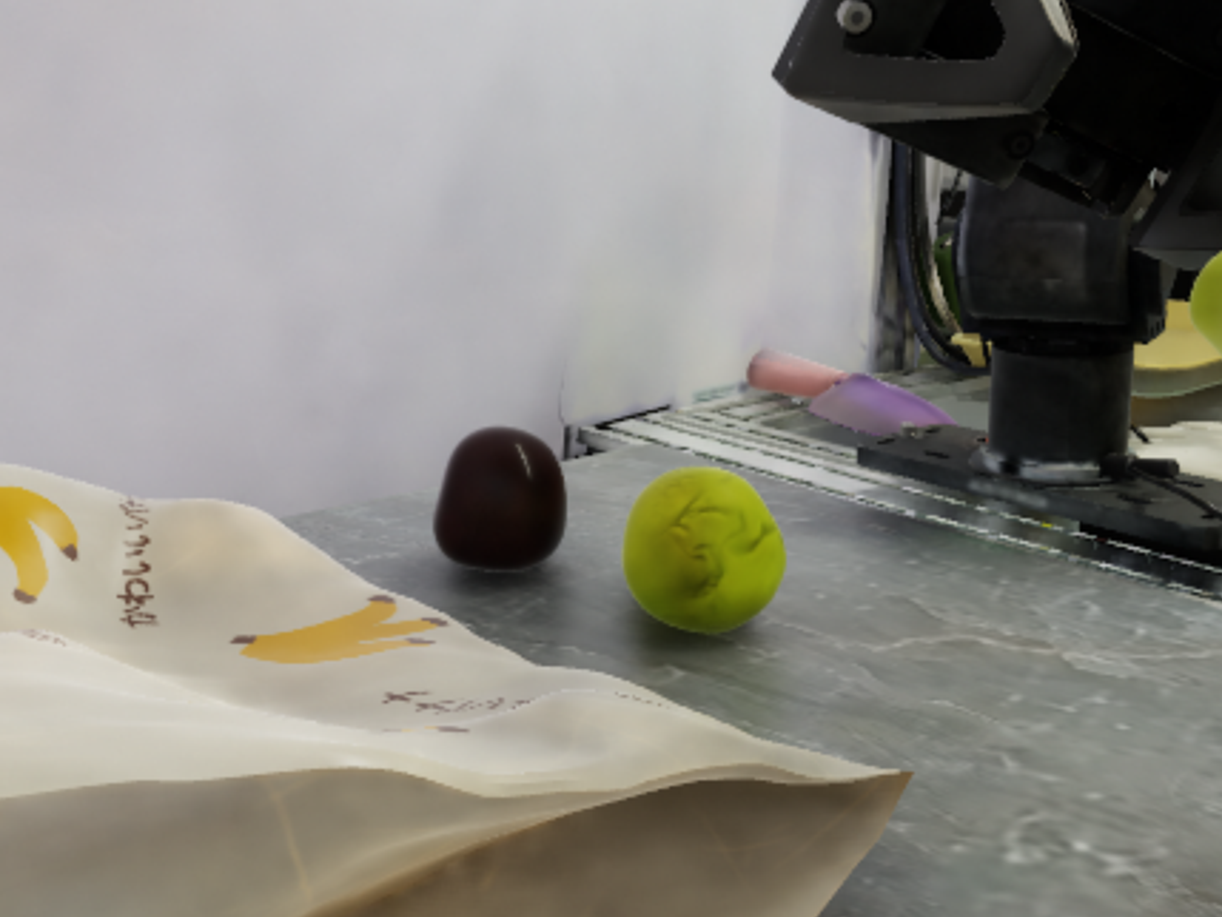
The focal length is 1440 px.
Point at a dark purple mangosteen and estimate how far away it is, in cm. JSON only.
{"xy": [508, 531], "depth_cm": 59.7}
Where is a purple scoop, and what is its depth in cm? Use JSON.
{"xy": [833, 388], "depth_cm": 88.6}
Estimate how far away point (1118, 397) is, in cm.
63.7
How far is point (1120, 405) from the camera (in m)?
0.640
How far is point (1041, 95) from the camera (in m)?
0.280
